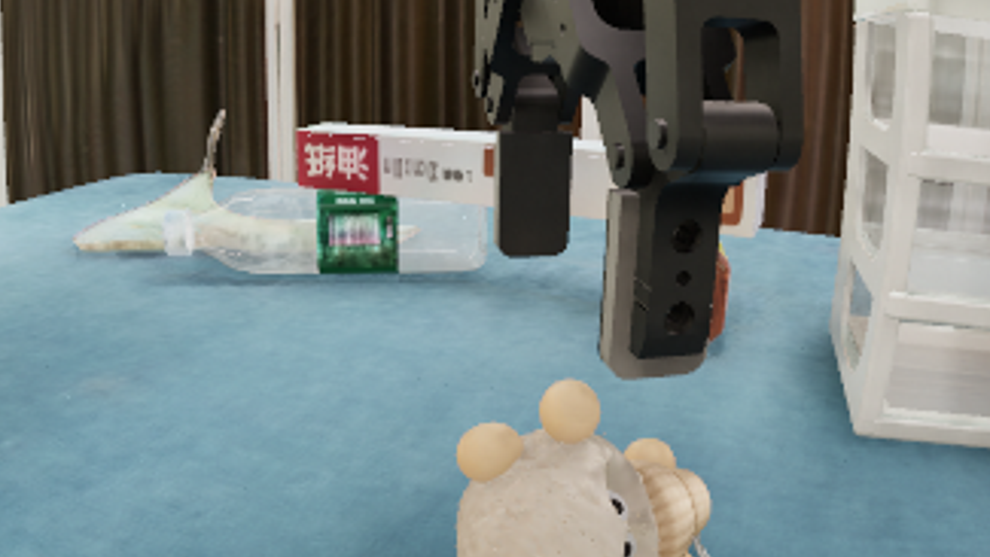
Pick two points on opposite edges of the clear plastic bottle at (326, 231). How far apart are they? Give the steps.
Real size: about 21.0 cm
Opposite edges: (185, 231), (487, 231)
Size in pixels = 487 - 185 = 302 px
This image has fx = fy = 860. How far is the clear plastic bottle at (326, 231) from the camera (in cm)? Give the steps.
Depth = focal length * real size / size in pixels = 860 * 21.0 / 302 = 59.8 cm
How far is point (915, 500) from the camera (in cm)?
28.8
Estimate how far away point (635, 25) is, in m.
0.168
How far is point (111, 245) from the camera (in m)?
0.660
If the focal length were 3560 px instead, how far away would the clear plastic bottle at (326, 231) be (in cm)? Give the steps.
Depth = focal length * real size / size in pixels = 3560 * 21.0 / 302 = 247.5 cm
